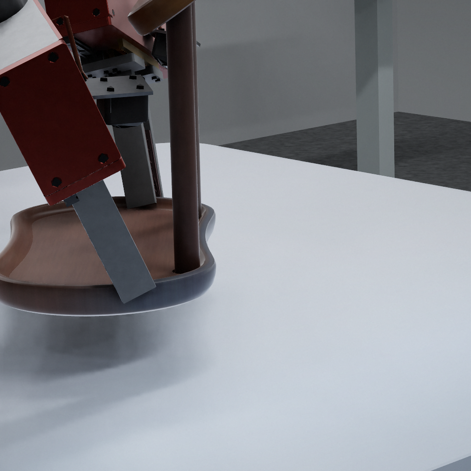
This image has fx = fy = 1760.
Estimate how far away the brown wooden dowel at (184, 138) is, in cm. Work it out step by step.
Actual size ≈ 1.5 cm
Edges: (170, 139), (195, 138)
Size in pixels = √((195 − 170)² + (139 − 138)²) = 25 px
Depth = focal length × actual size / size in pixels = 1760 × 1.5 / 25 = 105.6 cm
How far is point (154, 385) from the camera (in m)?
0.990
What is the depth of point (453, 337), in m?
1.059
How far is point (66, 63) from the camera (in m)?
0.833
